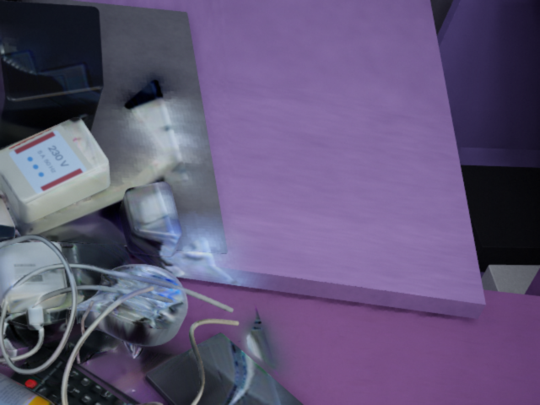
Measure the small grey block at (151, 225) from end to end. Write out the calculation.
Actual size ≈ 5.5 cm
Edges: (142, 185), (158, 255)
Apparent size = √((158 - 142)² + (255 - 185)²) = 72 px
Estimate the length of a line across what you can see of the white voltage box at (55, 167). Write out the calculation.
Actual size ≈ 7.9 cm
Edges: (2, 191), (100, 148)
Apparent size = √((100 - 2)² + (191 - 148)²) = 107 px
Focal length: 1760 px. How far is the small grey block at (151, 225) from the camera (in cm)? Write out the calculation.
Distance = focal length · actual size / apparent size = 1760 · 5.5 / 72 = 134.4 cm
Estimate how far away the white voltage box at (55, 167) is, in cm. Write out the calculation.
Distance = focal length · actual size / apparent size = 1760 · 7.9 / 107 = 129.9 cm
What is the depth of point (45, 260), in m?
1.257
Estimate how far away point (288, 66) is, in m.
1.513
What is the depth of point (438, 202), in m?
1.449
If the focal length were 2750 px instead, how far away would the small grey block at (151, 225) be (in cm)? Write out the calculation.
Distance = focal length · actual size / apparent size = 2750 · 5.5 / 72 = 210.1 cm
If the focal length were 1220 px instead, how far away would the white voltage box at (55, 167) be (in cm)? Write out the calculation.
Distance = focal length · actual size / apparent size = 1220 · 7.9 / 107 = 90.1 cm
